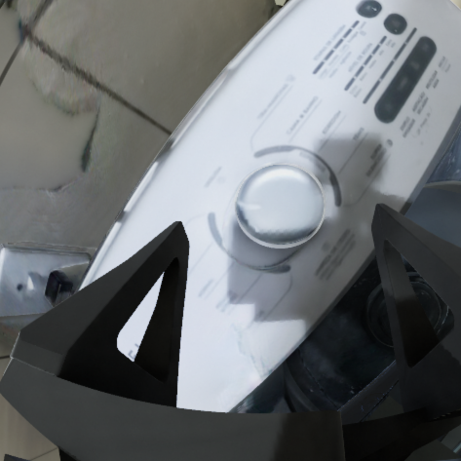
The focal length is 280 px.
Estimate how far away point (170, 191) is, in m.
0.20
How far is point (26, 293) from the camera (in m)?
0.18
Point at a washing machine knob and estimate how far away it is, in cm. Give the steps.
Position in the image: (276, 216)
Edges: (235, 206), (326, 206)
Apparent size = 326 - 235 = 91 px
Physical size ≈ 5.6 cm
Distance = focal length · physical size / apparent size = 280 · 5.6 / 91 = 17.2 cm
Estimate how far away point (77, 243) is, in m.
0.25
